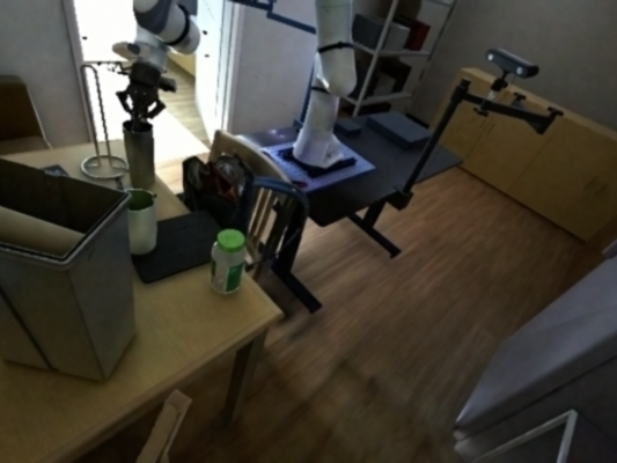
* **pixel [270, 9] camera distance:** 139.8 centimetres
* **camera proximity the black bag at [223, 188] vs the metal container at [141, 144]:** the metal container
* **estimated depth of pixel [208, 425]:** 128.8 centimetres
* **pixel [76, 370] distance from lens:** 60.0 centimetres
* **pixel [159, 435] camera depth:** 49.5 centimetres
* **pixel [472, 374]/pixel [343, 387] farther from lens:** pixel [472, 374]
* **pixel [572, 392] depth from viewpoint:** 101.8 centimetres
* **the black bag at [223, 188] / the metal container at [141, 144] distance:** 28.8 centimetres
